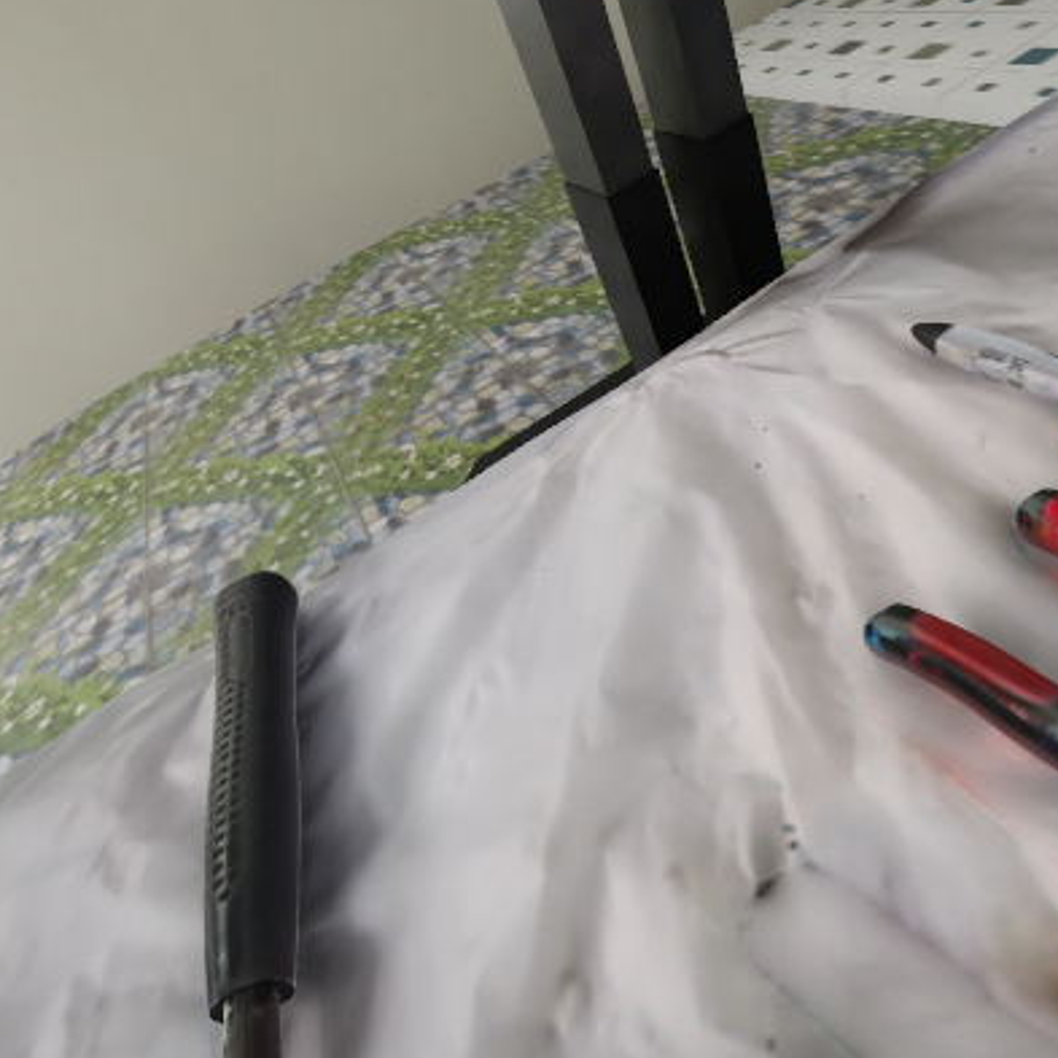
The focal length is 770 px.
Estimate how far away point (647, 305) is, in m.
0.659
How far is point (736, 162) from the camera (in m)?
0.633
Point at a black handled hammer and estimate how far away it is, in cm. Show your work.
Pixel: (267, 892)
Edge pixels: (202, 868), (298, 870)
Size in pixels = √((298 - 202)² + (870 - 868)²) = 96 px
Actual size ≈ 2.3 cm
Distance from the camera = focal length × actual size / size in pixels = 770 × 2.3 / 96 = 18.4 cm
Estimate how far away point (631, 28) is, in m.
0.607
